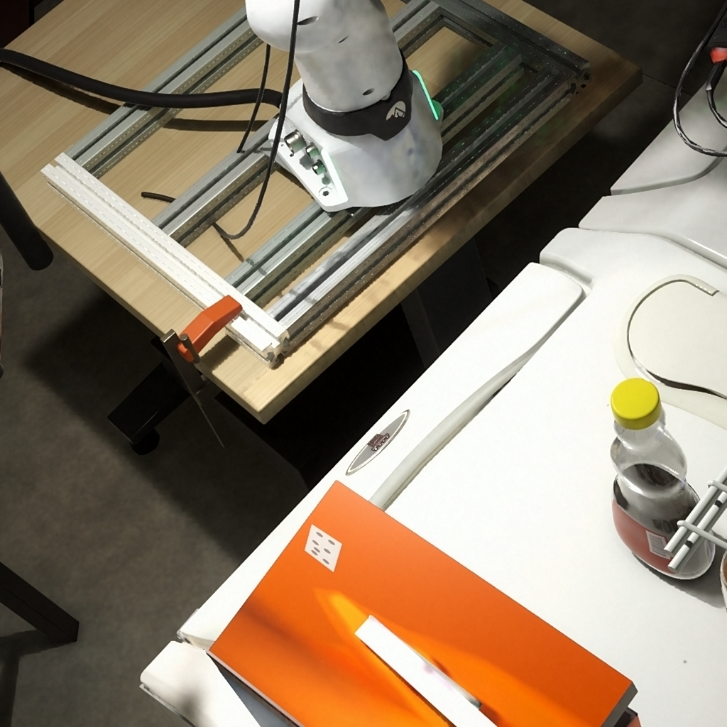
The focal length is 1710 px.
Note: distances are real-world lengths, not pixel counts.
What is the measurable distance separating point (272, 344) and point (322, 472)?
26.21 inches

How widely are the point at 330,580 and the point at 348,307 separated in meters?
0.680

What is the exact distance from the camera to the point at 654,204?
71.88 inches

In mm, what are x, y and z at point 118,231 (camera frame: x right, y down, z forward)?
(-290, -157, 2026)

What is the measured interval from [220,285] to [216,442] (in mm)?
989

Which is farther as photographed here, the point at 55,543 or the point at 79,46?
the point at 55,543

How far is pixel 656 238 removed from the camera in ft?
5.774

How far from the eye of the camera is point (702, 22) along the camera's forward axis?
124.46 inches

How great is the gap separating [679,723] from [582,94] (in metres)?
0.840

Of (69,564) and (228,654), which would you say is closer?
(228,654)

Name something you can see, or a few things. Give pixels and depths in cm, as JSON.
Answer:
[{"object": "black cord", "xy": [46, 71], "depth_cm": 218.9}, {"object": "black furniture", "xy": [46, 614], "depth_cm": 267.5}]

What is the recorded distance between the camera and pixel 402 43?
2.102 m

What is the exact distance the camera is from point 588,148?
306.2 cm

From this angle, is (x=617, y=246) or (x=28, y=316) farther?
(x=28, y=316)

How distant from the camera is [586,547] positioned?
1.578 metres

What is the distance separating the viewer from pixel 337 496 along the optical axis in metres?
1.313

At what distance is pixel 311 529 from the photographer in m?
1.309

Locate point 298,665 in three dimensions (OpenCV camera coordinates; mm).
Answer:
(-48, 224, 1267)
